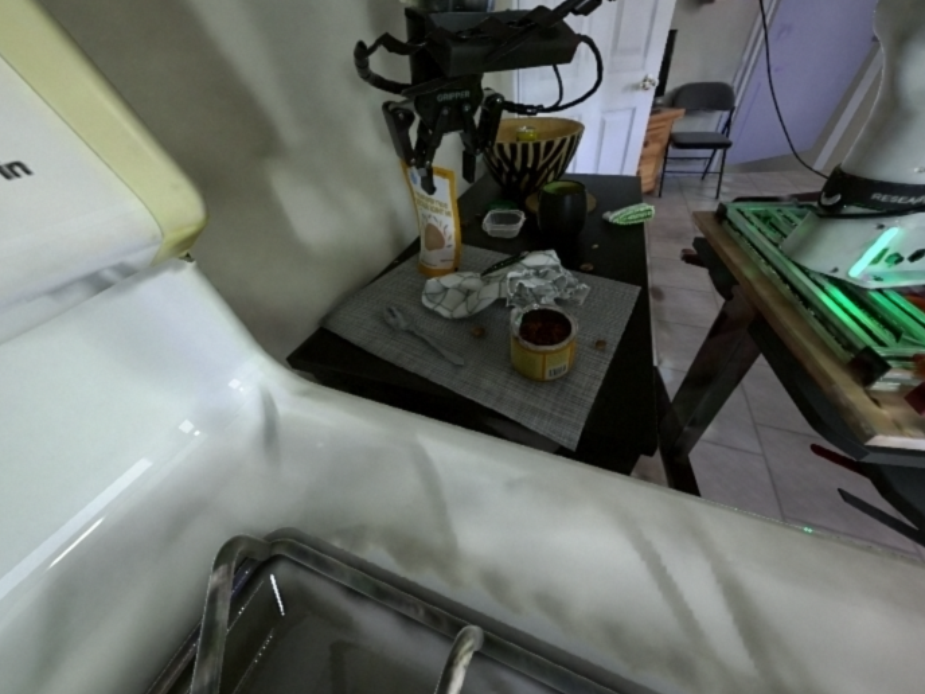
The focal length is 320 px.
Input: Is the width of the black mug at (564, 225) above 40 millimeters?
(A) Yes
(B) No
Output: A
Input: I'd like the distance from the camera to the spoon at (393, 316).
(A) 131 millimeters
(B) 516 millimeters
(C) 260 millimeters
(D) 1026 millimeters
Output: B
